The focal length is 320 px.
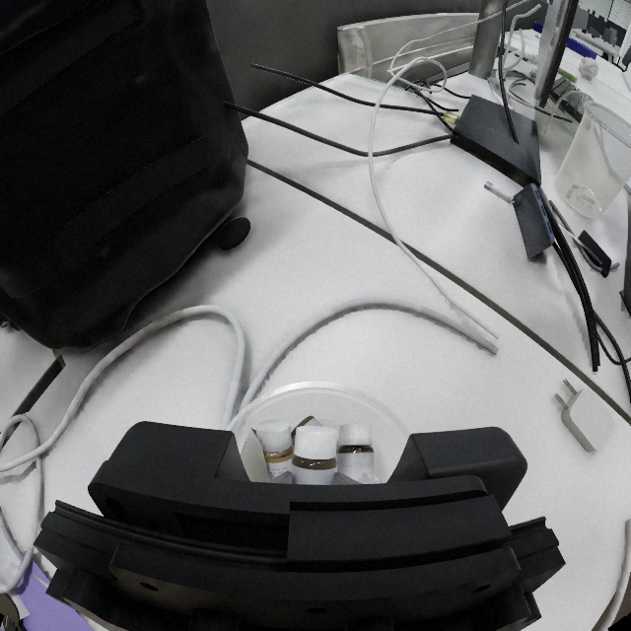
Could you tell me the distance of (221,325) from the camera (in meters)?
0.279

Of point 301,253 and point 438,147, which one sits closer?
point 301,253

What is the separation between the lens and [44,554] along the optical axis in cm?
2.6

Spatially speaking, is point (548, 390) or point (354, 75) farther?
point (354, 75)

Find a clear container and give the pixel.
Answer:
(591, 165)

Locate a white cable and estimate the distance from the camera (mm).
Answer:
(38, 479), 204 mm

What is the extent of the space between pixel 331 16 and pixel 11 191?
0.607m

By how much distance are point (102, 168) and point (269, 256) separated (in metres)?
0.180

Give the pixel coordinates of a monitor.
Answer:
(549,49)

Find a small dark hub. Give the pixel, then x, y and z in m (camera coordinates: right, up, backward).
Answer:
[536, 219], at (0.249, 0.108, -0.289)

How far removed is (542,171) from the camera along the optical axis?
371 mm

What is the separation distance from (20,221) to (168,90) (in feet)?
0.541

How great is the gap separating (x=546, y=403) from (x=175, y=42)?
472mm

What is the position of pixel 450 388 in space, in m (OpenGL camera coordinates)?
(0.110, -0.060, -0.241)

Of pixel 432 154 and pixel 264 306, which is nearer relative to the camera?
pixel 264 306

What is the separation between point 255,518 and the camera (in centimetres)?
3.4

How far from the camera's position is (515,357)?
0.812ft

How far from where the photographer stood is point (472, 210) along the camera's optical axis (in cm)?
33.0

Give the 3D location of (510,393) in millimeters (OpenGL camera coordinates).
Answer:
(167, -67, -233)

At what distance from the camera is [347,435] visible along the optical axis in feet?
0.612

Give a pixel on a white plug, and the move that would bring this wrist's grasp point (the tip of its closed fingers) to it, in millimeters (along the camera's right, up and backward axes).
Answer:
[596,420], offset (252, -11, -48)

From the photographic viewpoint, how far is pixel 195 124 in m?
0.244
